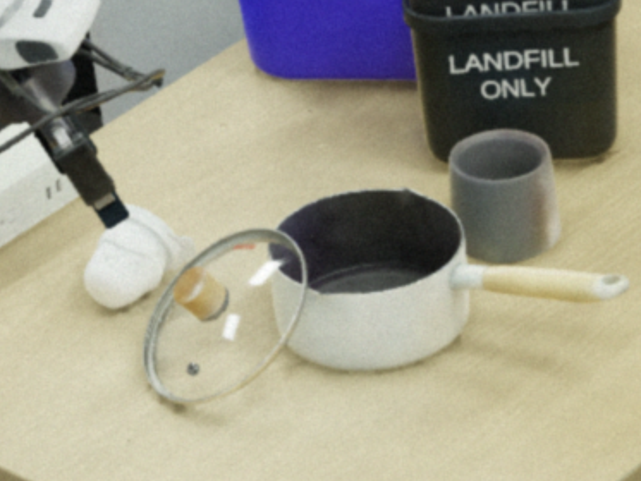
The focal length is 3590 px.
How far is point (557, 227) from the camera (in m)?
3.08
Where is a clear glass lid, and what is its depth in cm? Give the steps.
Location: (234, 299)
Opposite edges: (153, 389), (297, 245)
Apparent span = sqrt((297 - 153)^2 + (389 - 245)^2) = 204 px
Physical span: about 16.8 cm
Distance from the camera = focal length * physical span / apparent span = 3590 * 16.8 / 204 = 295.6 cm
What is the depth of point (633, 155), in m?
3.19
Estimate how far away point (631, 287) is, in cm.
301.0
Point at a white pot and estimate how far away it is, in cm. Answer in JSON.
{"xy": [408, 282], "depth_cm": 304.9}
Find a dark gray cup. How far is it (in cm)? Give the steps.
Location: (516, 184)
Opposite edges: (494, 130), (512, 262)
Apparent span = sqrt((512 - 494)^2 + (262 - 130)^2) = 133 px
Physical span: about 11.9 cm
Distance from the camera = focal length * physical span / apparent span = 3590 * 11.9 / 133 = 321.2 cm
